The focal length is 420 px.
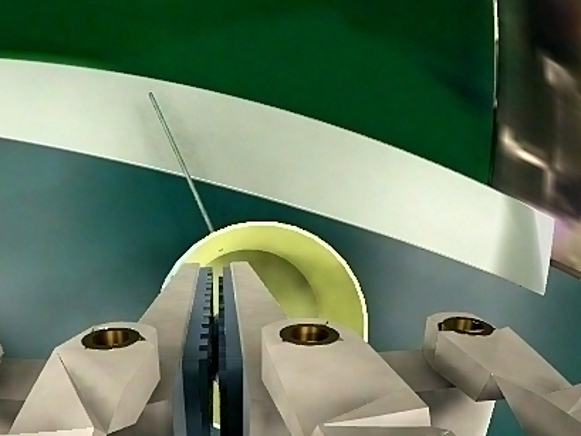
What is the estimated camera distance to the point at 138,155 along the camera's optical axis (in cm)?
18.4

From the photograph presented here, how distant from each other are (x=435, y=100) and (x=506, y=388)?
237 millimetres

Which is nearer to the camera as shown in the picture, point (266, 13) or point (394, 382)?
point (394, 382)

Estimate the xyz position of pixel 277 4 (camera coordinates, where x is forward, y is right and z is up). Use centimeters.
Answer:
(23.4, -0.3, 12.8)

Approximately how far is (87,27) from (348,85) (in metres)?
0.15

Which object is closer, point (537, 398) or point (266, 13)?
point (537, 398)

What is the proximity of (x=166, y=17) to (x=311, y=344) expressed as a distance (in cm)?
23.5

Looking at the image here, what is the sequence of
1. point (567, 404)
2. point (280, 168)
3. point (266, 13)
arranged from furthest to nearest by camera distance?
point (266, 13)
point (280, 168)
point (567, 404)

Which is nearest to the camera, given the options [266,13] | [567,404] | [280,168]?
[567,404]

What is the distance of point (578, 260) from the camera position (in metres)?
0.24

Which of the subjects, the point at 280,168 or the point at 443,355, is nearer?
the point at 443,355

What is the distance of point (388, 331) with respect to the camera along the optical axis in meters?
0.19

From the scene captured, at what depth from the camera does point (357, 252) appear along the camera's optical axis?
195mm

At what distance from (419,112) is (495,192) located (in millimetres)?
62

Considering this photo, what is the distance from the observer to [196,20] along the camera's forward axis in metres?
0.22

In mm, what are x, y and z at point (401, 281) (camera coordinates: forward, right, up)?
(197, 53, -29)

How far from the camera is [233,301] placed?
7.1 centimetres

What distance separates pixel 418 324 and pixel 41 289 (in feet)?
0.59

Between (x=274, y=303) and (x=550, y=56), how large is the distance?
31.0 cm

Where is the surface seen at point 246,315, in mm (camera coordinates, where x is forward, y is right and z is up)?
(61, -6, -15)

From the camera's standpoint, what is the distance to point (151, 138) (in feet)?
0.61

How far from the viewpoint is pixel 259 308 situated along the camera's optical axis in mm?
65

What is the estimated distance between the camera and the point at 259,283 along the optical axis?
0.08 m
